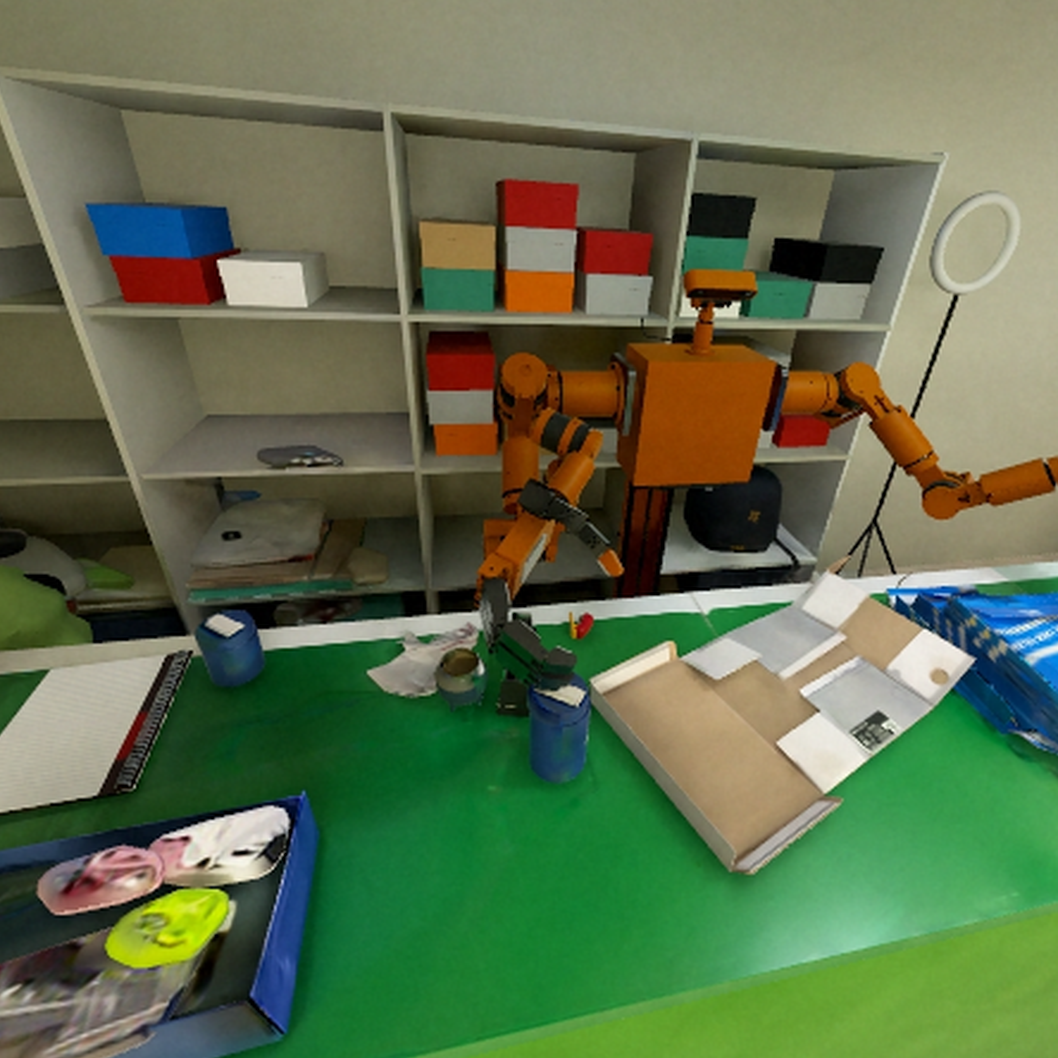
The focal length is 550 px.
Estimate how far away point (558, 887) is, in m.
0.66
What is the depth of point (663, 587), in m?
2.55
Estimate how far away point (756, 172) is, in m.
1.94
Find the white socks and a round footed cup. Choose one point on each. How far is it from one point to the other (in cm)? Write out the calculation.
White socks: at (256, 839), depth ≈ 58.5 cm
Round footed cup: at (465, 682), depth ≈ 83.8 cm
Gap across the image ≈ 19.3 cm
Depth gap = 83.8 - 58.5 = 25.3 cm
Straight-line distance = sqrt(gap across the image^2 + depth gap^2) = sqrt(19.3^2 + 25.3^2) = 31.8 cm
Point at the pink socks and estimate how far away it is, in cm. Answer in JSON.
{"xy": [101, 878], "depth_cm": 53.0}
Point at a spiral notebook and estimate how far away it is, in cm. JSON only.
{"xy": [110, 737], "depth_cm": 78.9}
